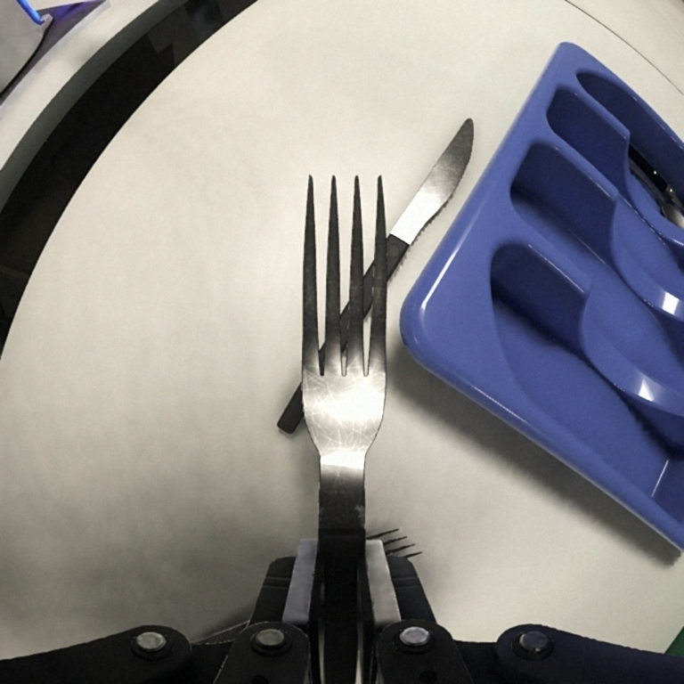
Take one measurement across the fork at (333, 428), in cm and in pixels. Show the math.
Actual size ≈ 1.7 cm
Endpoints: (307, 428), (379, 429)
Size in pixels = √((379 − 307)² + (429 − 428)²) = 72 px
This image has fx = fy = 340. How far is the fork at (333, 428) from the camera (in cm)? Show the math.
Distance from the camera = focal length × actual size ÷ size in pixels = 340 × 1.7 ÷ 72 = 8.0 cm
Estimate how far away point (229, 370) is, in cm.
16.6
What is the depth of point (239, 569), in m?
0.16
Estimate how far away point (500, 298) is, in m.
0.17
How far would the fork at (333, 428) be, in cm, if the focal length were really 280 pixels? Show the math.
Distance from the camera = focal length × actual size ÷ size in pixels = 280 × 1.7 ÷ 72 = 6.6 cm
